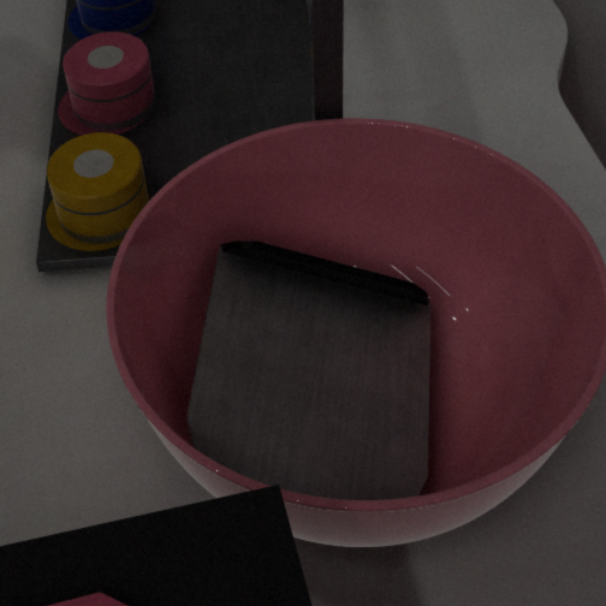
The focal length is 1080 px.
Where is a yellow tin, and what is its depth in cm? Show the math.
Pixel: (104, 180)
Edge pixels: (86, 134), (112, 241)
Apparent size = √((112 - 86)² + (241 - 134)²) = 110 px
Actual size ≈ 4.5 cm
Depth = focal length × actual size / apparent size = 1080 × 4.5 / 110 = 44.2 cm
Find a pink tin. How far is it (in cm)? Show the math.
Pixel: (111, 73)
Edge pixels: (99, 32), (121, 129)
Apparent size = √((121 - 99)² + (129 - 32)²) = 99 px
Actual size ≈ 4.6 cm
Depth = focal length × actual size / apparent size = 1080 × 4.6 / 99 = 50.2 cm
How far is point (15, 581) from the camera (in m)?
0.201
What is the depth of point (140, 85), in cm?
47.1
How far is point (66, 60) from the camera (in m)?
0.474
